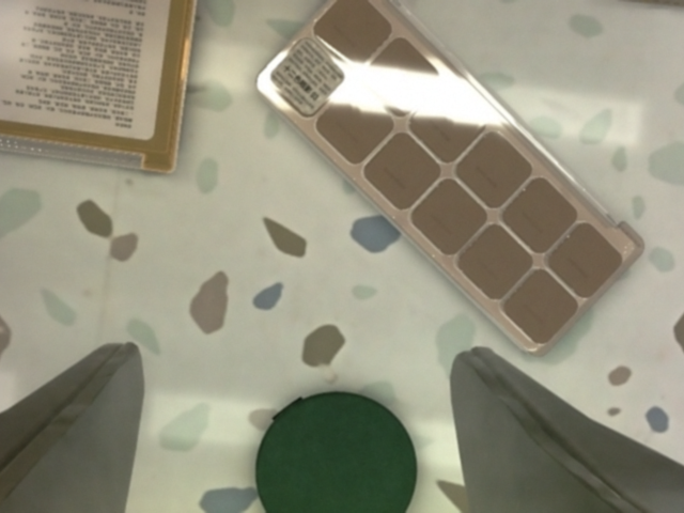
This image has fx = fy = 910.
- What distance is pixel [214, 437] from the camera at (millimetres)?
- about 300 millimeters
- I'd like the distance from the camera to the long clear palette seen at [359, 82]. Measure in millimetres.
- about 284 millimeters
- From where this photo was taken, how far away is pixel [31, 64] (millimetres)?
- about 275 millimeters
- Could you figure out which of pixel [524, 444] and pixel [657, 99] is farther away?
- pixel [657, 99]
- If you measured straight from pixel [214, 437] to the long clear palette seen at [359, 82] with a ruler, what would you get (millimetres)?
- about 125 millimeters
